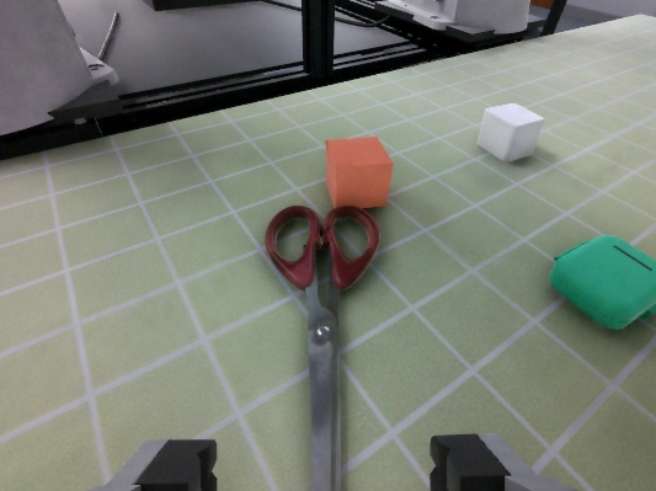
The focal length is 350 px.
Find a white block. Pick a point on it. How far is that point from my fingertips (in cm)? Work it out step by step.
Where the fingertips would meet: at (324, 463), depth: about 8.2 cm
White block: at (517, 135), depth: about 26.3 cm
Ahead = object depth - fingertip depth = 26.3 - 8.2 = 18.1 cm
Right of the fingertips: about 13.9 cm
Down from the fingertips: about -13.3 cm
Distance = sqrt(ahead^2 + right^2 + down^2) = sqrt(18.1^2 + 13.9^2 + (-13.3)^2) = 26.4 cm
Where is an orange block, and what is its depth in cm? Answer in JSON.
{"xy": [347, 175], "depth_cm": 21.0}
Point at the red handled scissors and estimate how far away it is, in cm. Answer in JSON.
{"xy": [345, 273], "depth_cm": 18.3}
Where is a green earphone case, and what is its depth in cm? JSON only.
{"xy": [597, 287], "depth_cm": 16.8}
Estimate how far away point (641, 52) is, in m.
0.498
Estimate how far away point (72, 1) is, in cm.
69.6
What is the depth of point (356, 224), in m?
0.223
